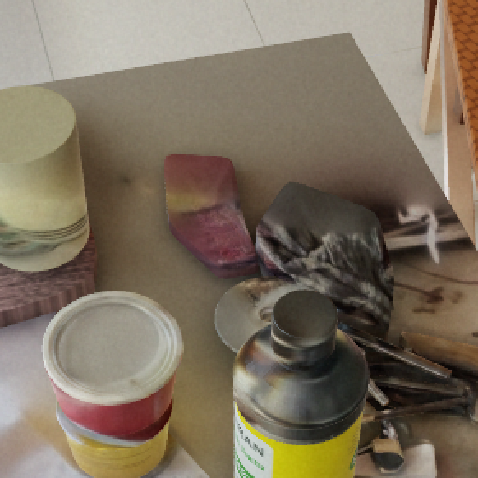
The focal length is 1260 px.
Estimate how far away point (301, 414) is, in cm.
86.4
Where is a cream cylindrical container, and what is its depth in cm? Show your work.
Location: (15, 212)
Edge pixels: (7, 87), (52, 267)
Apparent size = √((52 − 7)² + (267 − 87)²) = 186 px
Physical size ≈ 16.5 cm
Distance = focal length × physical size / apparent size = 1260 × 16.5 / 186 = 111.8 cm
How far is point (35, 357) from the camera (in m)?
1.141
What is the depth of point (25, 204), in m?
1.086
